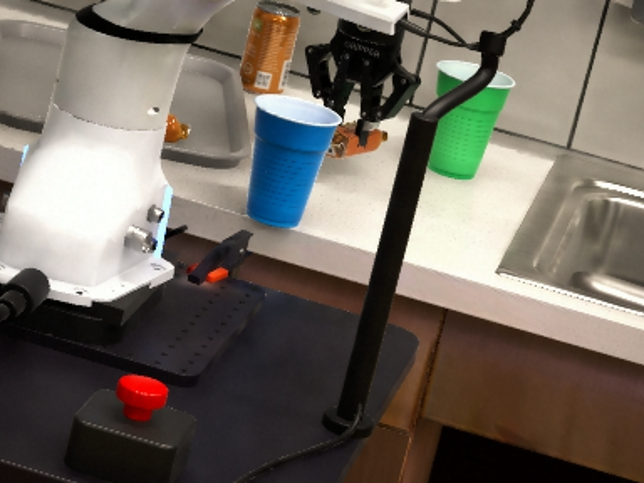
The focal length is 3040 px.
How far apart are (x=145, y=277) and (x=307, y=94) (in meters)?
0.893

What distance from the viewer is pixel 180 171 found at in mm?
3238

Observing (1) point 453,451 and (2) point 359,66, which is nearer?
(2) point 359,66

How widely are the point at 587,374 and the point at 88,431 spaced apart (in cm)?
82.2

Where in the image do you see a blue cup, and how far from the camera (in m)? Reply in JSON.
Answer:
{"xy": [289, 138], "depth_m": 3.090}

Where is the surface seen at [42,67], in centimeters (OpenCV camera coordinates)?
(-32.2, -20.0, 349.7)

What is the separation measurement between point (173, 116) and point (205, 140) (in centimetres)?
5.5

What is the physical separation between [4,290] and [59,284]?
77 mm

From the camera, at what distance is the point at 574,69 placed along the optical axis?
12.069ft

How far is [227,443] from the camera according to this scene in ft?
8.611

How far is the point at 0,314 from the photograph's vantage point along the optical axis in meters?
2.622

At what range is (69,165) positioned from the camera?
277.8 centimetres

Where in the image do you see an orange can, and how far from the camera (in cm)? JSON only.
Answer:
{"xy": [275, 44], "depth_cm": 358.9}

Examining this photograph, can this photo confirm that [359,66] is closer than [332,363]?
No

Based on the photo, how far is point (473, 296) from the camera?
311.8cm

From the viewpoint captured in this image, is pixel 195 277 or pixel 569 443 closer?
pixel 195 277

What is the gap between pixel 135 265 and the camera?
111.56 inches

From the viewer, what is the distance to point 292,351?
2.888m

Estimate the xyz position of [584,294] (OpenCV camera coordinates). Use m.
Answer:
(0.271, 0.055, 3.144)
